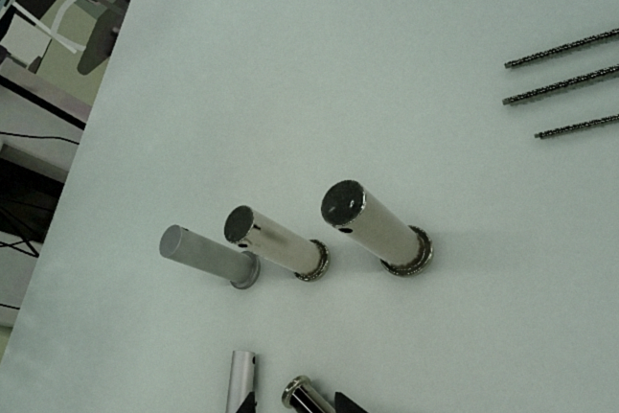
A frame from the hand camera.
L/R offset from the jaws to the thick pin at column 198, row 255 - left 4.8 cm
left-right and up-down from the tool axis to the silver metal pin at column 259, row 227 - left 1.3 cm / up 6.1 cm
approach-axis distance from the fingertips to the thick pin at column 198, row 255 - 8.1 cm
